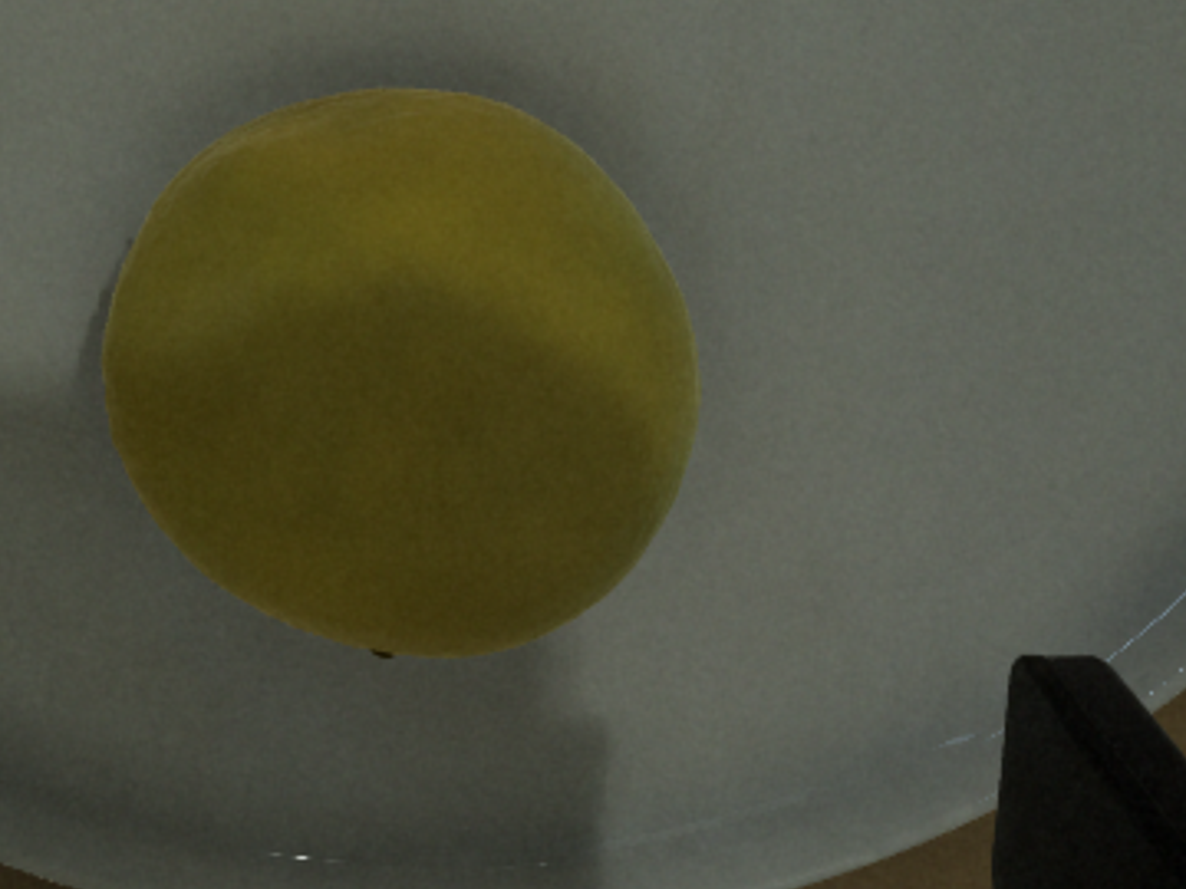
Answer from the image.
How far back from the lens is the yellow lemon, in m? 0.226 metres
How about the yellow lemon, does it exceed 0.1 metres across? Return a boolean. false
